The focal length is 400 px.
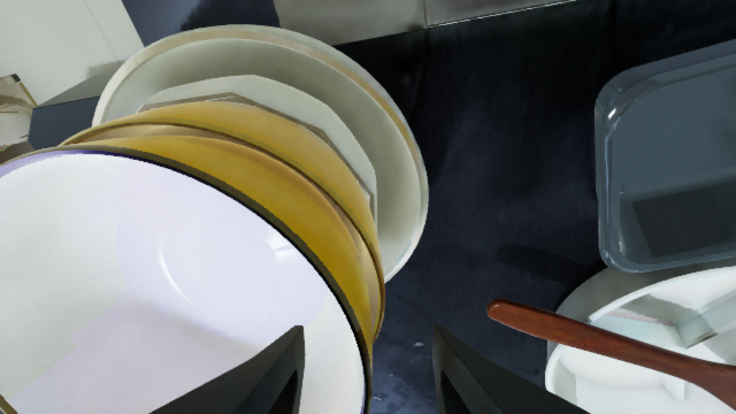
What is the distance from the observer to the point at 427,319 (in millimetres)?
331

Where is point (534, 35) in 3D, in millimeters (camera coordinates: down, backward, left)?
(-85, -200, -82)

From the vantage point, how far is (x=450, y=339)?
116mm

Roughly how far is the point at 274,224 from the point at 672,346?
33.6 centimetres

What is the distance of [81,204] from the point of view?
147mm

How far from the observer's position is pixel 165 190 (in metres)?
0.166

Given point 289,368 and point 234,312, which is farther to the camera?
point 234,312

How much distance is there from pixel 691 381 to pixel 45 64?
1.370 meters

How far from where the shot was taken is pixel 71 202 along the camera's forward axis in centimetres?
14.3

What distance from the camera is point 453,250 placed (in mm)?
286

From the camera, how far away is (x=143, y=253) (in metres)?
0.180

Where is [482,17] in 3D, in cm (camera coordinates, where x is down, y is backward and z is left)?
(-8.9, -19.0, -5.4)

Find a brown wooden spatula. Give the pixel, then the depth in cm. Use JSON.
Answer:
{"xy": [689, 367], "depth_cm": 26.8}

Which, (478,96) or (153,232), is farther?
(478,96)

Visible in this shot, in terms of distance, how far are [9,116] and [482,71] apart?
1.256 metres

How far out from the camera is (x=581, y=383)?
13.60 inches

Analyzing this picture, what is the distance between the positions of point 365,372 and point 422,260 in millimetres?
188
